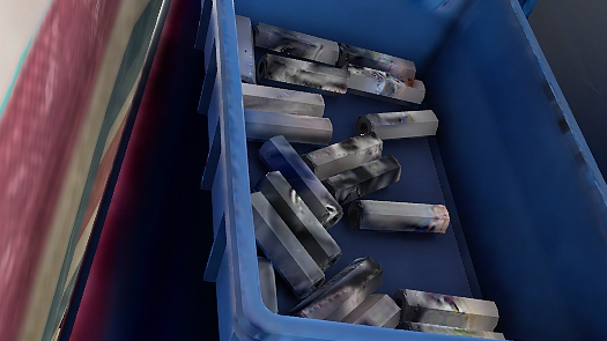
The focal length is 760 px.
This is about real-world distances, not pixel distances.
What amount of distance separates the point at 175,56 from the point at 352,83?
0.056m

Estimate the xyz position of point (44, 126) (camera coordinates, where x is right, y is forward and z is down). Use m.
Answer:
(-0.061, 0.177, -0.010)

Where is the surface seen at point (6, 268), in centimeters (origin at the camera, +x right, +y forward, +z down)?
(-6.1, 15.6, 2.0)

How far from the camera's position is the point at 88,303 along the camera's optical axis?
0.541 ft

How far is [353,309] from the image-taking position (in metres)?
0.183

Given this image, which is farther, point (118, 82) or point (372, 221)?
point (118, 82)

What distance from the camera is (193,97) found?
0.219 metres

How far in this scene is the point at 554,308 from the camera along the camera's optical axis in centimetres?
18.3

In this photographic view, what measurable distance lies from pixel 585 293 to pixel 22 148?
0.426 ft

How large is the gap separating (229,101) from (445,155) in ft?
0.344

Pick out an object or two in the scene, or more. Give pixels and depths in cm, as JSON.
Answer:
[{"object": "hex standoff", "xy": [387, 132], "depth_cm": 22.9}]

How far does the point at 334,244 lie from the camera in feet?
0.619

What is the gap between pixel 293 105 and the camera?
21.8 cm

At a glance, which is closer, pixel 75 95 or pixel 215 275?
pixel 215 275

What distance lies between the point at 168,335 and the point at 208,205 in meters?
0.040

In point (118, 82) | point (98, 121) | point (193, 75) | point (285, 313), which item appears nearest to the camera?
point (285, 313)

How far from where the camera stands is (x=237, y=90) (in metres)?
0.155

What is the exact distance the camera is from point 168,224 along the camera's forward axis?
18.6 centimetres
